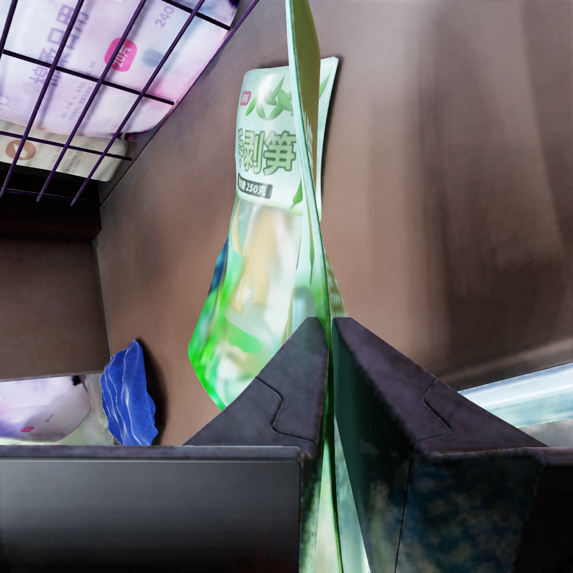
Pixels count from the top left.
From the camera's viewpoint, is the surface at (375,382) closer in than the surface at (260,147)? yes
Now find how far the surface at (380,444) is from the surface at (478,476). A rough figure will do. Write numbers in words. one inch
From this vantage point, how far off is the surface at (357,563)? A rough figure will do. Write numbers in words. four inches
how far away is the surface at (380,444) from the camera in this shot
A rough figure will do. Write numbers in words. three inches
